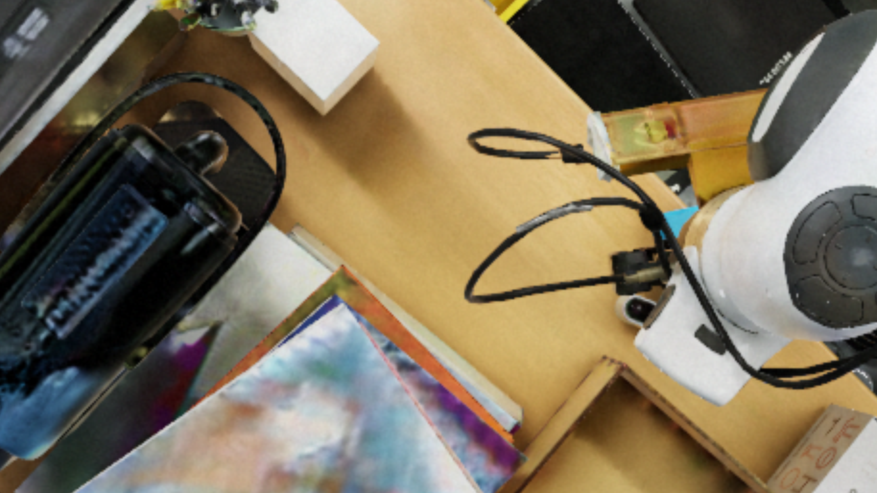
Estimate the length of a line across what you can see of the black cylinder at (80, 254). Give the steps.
Physical size ≈ 11.8 cm
Edges: (27, 204), (166, 335)
Size in pixels = sqrt((166 - 27)^2 + (335 - 204)^2) = 191 px
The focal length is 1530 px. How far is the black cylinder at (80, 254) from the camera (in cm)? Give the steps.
Depth = focal length * physical size / size in pixels = 1530 * 11.8 / 191 = 94.5 cm
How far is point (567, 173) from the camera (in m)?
1.14
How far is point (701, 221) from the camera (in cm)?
88.9
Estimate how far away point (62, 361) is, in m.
0.90
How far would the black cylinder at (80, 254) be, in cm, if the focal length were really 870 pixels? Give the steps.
Depth = focal length * physical size / size in pixels = 870 * 11.8 / 191 = 53.7 cm
